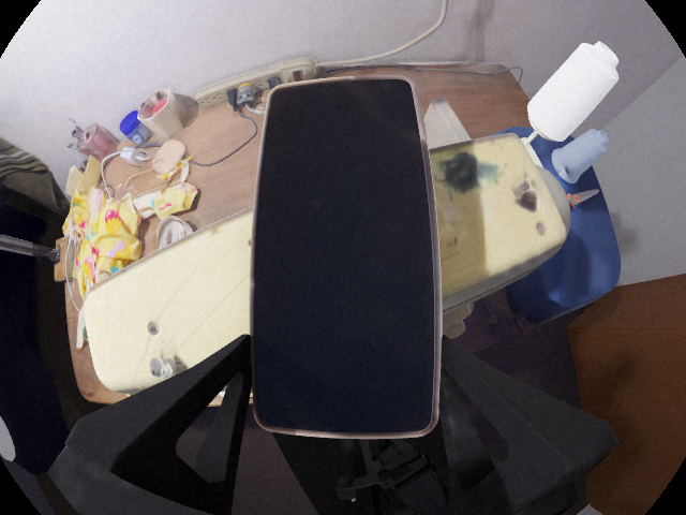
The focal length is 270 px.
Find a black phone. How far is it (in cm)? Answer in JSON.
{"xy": [347, 251], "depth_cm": 10.7}
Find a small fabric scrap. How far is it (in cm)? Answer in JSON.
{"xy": [182, 167], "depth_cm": 45.2}
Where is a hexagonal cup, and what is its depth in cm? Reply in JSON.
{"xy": [176, 120], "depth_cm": 43.9}
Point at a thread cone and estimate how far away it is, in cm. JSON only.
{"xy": [577, 78], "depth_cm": 12.2}
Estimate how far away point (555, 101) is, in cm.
15.3
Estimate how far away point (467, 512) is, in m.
0.054
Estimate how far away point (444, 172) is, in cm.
14.7
